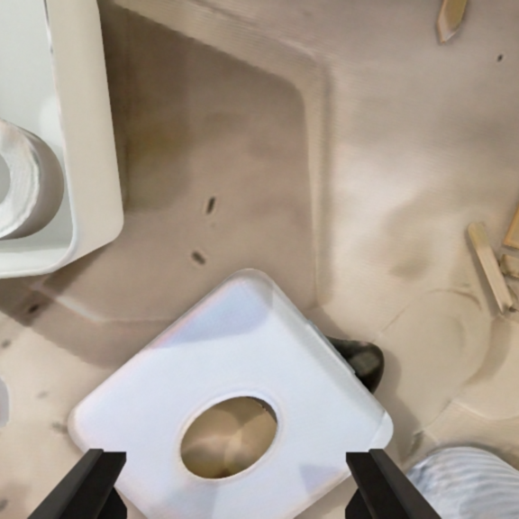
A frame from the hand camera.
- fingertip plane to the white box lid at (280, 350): 0.056 metres
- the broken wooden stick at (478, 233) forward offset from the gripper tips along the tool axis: 0.081 metres
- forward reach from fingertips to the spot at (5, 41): 0.062 metres
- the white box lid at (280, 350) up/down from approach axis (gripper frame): up by 0.025 metres
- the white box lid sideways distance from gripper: right by 0.020 metres
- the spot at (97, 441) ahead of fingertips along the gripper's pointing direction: 0.066 metres
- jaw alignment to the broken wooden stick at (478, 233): right by 0.128 metres / up by 0.081 metres
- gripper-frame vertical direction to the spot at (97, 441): down
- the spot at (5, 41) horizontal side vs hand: left
